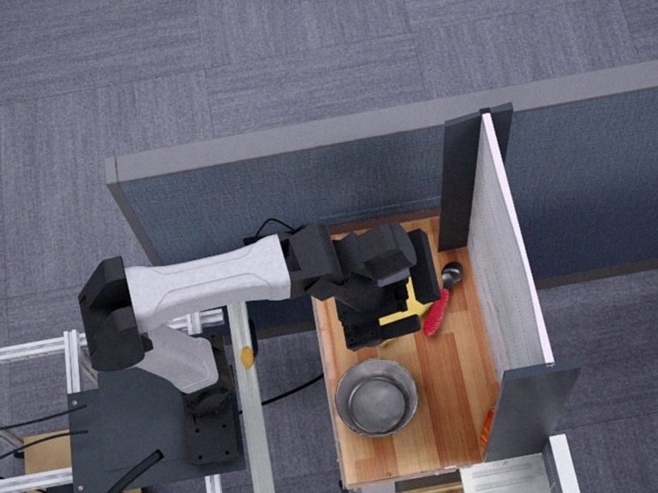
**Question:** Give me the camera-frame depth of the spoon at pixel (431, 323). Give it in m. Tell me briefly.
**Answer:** Close to 1.66 metres.

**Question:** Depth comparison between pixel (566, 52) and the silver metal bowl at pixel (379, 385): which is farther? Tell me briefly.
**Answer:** Pixel (566, 52) is further away.

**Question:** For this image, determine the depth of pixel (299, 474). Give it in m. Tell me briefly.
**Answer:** It's 2.20 metres away.

